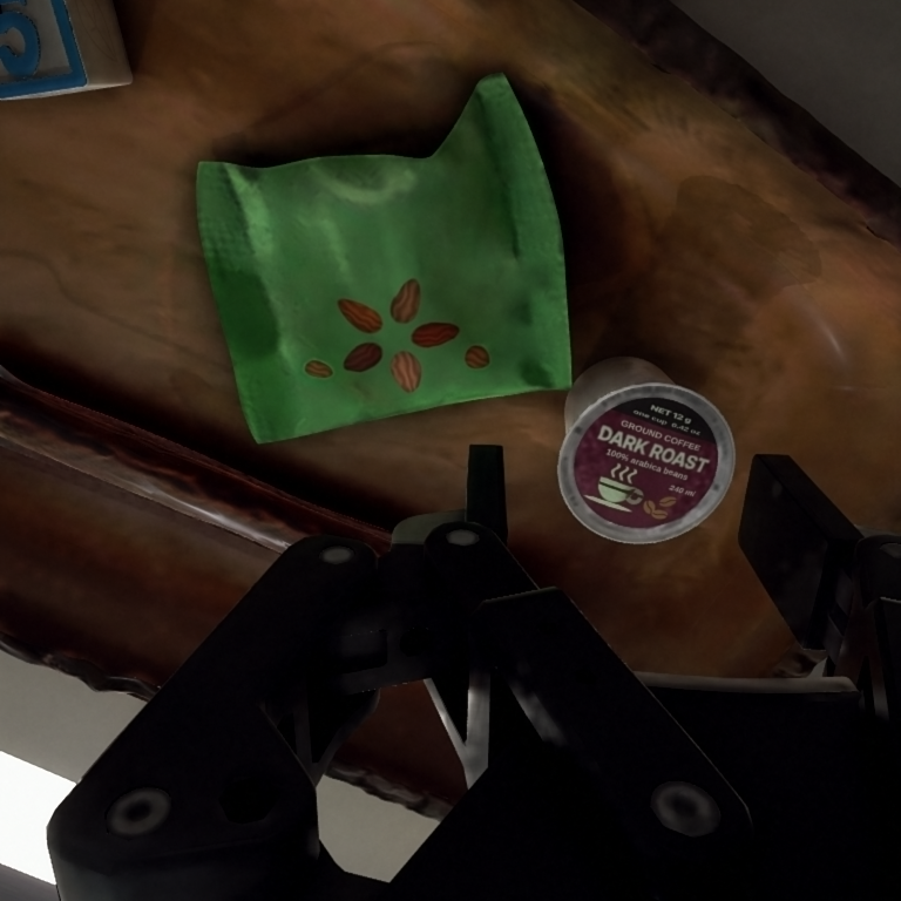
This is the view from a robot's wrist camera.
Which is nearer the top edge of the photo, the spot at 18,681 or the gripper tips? The gripper tips are nearer the top of the photo than the spot at 18,681.
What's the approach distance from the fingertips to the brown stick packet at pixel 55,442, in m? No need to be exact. I'd say 0.08 m.
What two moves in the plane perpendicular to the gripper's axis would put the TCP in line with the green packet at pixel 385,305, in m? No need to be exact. To line the gripper up with the green packet at pixel 385,305 in its own frame, it should move 0.06 m to the left and 0.02 m up.
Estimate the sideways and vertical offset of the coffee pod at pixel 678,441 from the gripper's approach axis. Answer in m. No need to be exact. Shift 0.03 m to the right and 0.01 m down.
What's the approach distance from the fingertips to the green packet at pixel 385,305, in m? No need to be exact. I'd say 0.07 m.
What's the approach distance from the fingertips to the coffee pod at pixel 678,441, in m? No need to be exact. I'd say 0.05 m.
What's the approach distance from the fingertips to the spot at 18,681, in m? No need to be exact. I'd say 0.12 m.
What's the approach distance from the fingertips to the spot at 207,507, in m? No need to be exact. I'd say 0.08 m.
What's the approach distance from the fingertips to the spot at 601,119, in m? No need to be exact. I'd say 0.09 m.
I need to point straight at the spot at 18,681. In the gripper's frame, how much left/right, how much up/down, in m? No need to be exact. To center the spot at 18,681 on the tool axis, the gripper moves 0.23 m to the left and 0.15 m down.
